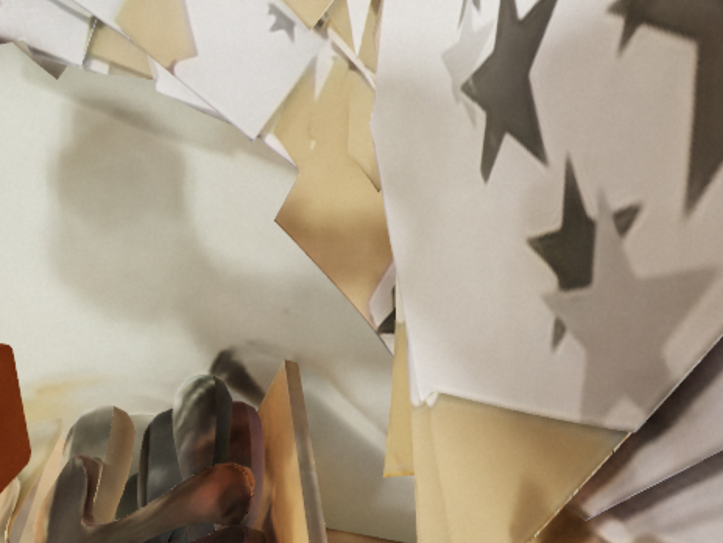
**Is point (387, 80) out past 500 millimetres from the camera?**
no

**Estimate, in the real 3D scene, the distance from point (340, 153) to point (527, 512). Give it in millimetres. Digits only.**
387

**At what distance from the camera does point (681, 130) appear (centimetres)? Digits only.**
11.2

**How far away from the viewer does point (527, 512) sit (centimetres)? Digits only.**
15.8

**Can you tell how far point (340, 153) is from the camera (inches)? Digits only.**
20.3

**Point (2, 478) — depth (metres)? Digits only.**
0.067

